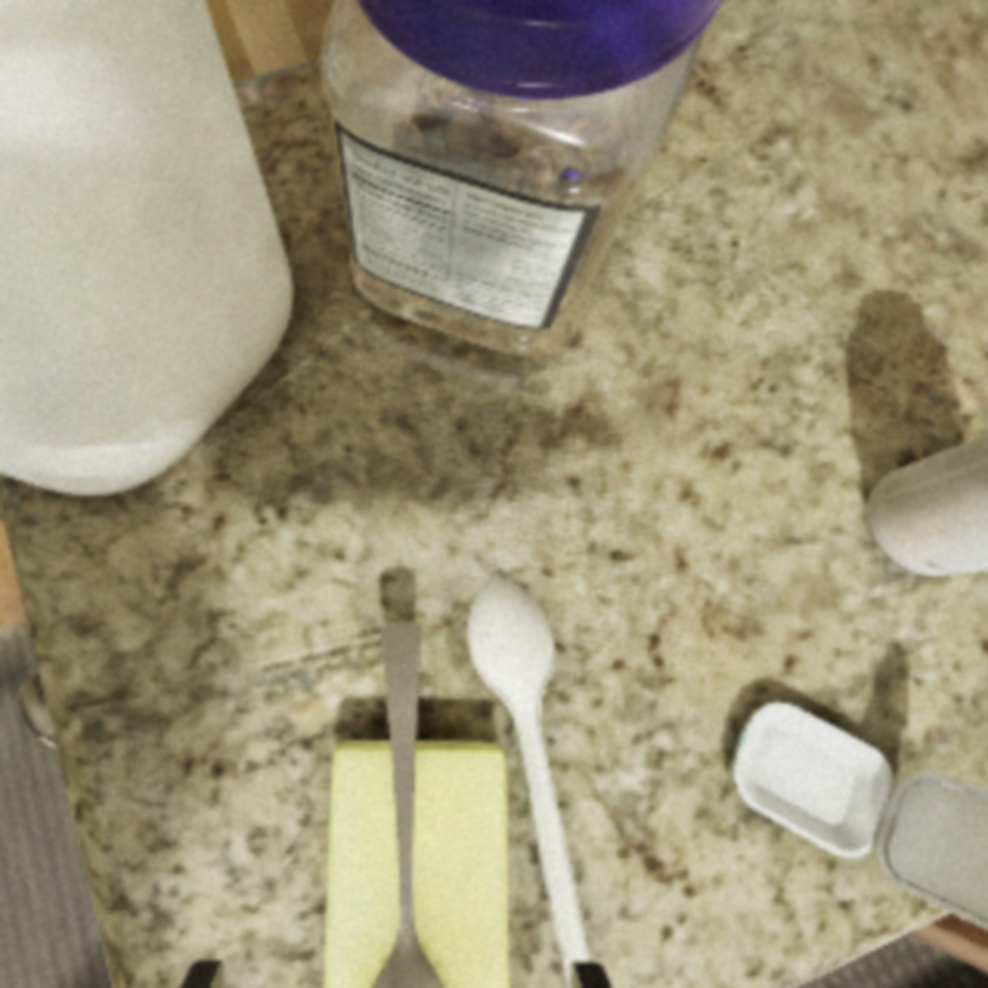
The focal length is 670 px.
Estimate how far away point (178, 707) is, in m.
0.287
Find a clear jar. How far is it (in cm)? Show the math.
Location: (528, 193)
Endpoints: (335, 148), (634, 197)
Apparent span = √((634 − 335)² + (197 − 148)²) = 303 px
Real span ≈ 10.5 cm
Distance from the camera = focal length × real span ÷ apparent span = 670 × 10.5 ÷ 303 = 23.2 cm
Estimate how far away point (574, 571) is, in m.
0.303
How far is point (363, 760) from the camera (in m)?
0.262
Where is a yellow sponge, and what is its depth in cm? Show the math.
Location: (459, 806)
Endpoints: (415, 919), (507, 917)
Apparent span = √((507 − 415)² + (919 − 917)²) = 92 px
Real span ≈ 3.4 cm
Distance from the camera = focal length × real span ÷ apparent span = 670 × 3.4 ÷ 92 = 24.8 cm
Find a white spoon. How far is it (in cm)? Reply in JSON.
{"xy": [509, 614], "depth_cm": 28.7}
